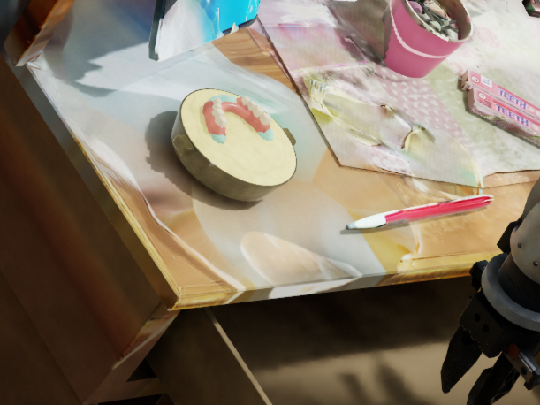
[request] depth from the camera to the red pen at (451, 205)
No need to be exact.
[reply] The red pen at (451, 205) sits about 2.4 m away.
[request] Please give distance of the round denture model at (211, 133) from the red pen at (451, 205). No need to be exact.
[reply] Just about 0.2 m.
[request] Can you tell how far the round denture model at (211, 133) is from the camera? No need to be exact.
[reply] Looks like 2.3 m.
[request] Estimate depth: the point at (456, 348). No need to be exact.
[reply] Somewhere near 2.3 m.
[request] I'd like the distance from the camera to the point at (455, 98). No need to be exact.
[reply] 2.5 m from the camera.
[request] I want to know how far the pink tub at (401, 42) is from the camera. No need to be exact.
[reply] 2.5 m or so.
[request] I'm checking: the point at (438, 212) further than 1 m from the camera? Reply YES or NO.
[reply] YES
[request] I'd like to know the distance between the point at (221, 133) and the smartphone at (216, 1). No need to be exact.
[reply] Roughly 0.1 m.
